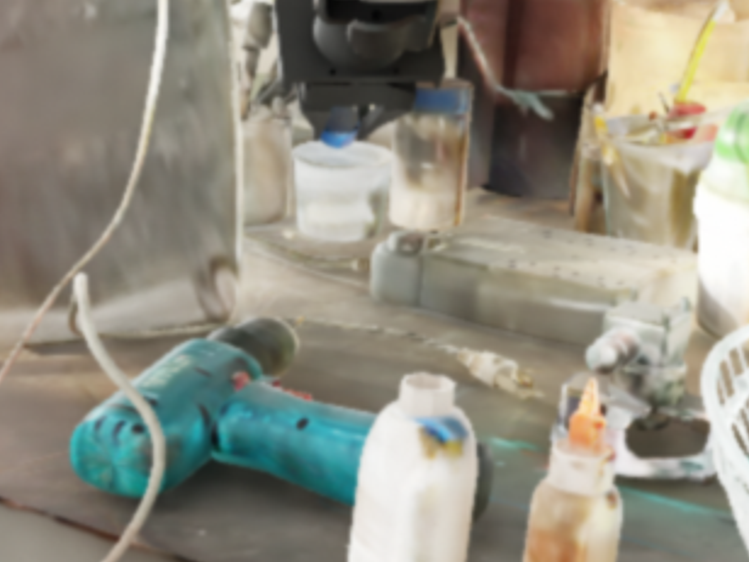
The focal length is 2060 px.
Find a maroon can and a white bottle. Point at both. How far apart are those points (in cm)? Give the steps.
Maroon can: pixel (567, 15), depth: about 142.5 cm
White bottle: pixel (407, 458), depth: about 84.2 cm
Difference across the image: about 34.5 cm
Depth difference = 142.5 - 84.2 = 58.3 cm
Straight-line distance = sqrt(difference across the image^2 + depth difference^2) = sqrt(34.5^2 + 58.3^2) = 67.7 cm
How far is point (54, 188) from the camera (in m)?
1.14
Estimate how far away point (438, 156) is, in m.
1.36
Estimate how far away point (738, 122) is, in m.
1.15
